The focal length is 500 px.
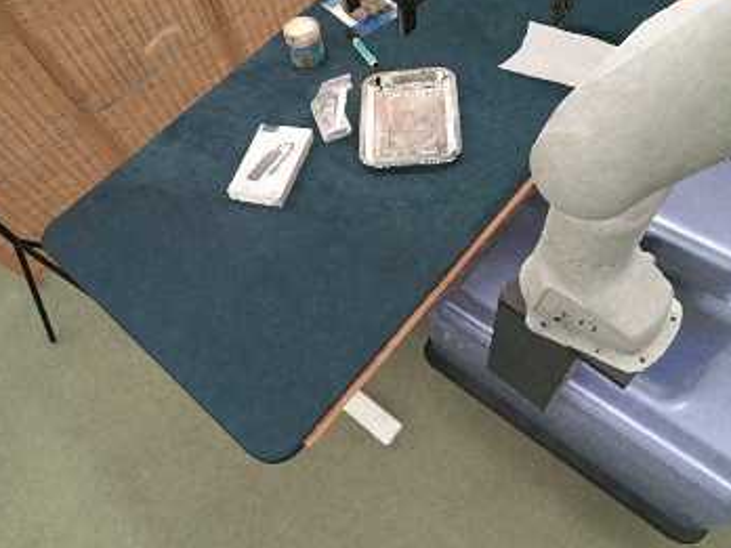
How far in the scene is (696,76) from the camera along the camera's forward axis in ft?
1.10

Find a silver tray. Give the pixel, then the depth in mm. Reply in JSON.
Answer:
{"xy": [414, 101], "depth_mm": 985}

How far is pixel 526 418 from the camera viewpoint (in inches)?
46.37

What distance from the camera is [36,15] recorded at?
1.28 m

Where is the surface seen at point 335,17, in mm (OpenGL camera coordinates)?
(-70, 596, -1168)

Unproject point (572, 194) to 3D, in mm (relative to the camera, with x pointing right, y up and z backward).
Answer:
(169, 65, -402)

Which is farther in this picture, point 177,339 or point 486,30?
point 486,30

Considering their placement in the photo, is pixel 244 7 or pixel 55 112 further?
pixel 244 7

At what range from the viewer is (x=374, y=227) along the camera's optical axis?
0.84 m

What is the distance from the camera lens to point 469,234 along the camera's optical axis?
809 mm

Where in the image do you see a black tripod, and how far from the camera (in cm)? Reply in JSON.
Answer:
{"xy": [19, 244], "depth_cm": 135.3}

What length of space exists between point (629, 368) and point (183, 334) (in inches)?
25.69

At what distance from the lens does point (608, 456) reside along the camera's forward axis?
101.3 centimetres

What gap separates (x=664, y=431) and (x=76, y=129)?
5.627 feet

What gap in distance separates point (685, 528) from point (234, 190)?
3.749 ft

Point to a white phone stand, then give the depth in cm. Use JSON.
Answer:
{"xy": [330, 103], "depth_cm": 101.0}

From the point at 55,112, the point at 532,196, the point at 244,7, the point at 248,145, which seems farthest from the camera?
the point at 244,7

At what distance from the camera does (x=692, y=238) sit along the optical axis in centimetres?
71.5

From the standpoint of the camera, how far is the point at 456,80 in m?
1.00

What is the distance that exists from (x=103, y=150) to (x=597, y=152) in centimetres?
161.9
